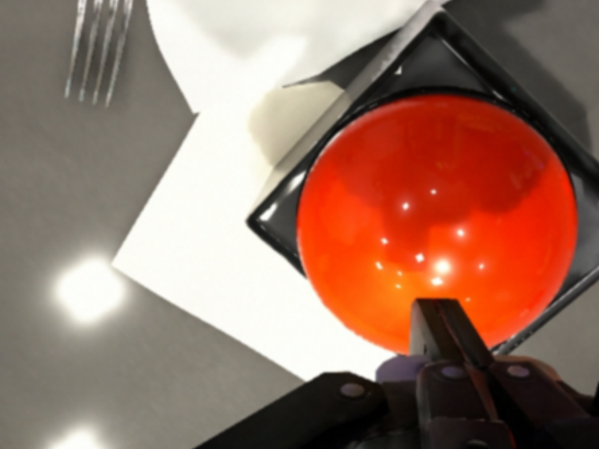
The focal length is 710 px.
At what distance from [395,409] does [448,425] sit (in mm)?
23

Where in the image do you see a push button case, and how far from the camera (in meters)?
(443, 217), 0.201 meters

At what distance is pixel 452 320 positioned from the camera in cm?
15.3

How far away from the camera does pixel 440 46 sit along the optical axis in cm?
21.9

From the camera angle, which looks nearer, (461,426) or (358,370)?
(461,426)

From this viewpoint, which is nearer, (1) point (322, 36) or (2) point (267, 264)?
(1) point (322, 36)

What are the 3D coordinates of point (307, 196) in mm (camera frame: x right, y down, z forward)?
(3, -9, 227)

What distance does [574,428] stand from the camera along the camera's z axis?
9.9 centimetres

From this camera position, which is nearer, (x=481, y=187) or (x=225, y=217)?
(x=481, y=187)

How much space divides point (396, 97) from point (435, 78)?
1.4 centimetres

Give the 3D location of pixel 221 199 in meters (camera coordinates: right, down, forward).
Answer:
(-0.036, -0.012, 0.329)

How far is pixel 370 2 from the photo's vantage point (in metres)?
0.291

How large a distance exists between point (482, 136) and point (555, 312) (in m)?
0.078

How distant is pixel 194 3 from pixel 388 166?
0.138m

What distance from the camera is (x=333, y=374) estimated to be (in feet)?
0.405

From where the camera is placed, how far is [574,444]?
0.095m

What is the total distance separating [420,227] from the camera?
0.202 meters

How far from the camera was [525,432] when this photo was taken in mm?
107

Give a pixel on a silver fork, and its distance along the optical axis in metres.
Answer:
[96, 18], 0.308 metres
